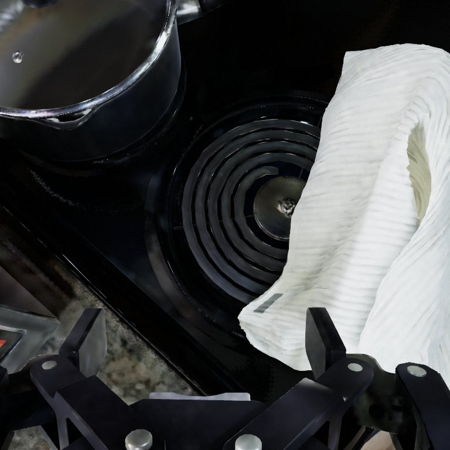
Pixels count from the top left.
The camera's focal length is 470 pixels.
### How far does the hand have to reach forward to get level with the saucepan at pixel column 156, row 94, in inches?
8.7 inches

### Relative to where the hand is now, is the saucepan at pixel column 156, row 94 left or right?
left

### how far left or right do the fingers have to go to be in line with the surface at column 154, row 241
Use inches.
left: 2.2 inches

### How far does the hand have to reach forward to get level with the surface at column 334, row 255, in inches?
7.0 inches

### From the fingertips, how far forward (along the gripper axis) is the surface at column 356, row 83, in inches?
9.2 inches

### How much lateral travel brings the tool tip in line with the surface at column 356, row 83, in inches?
right: 4.8 inches

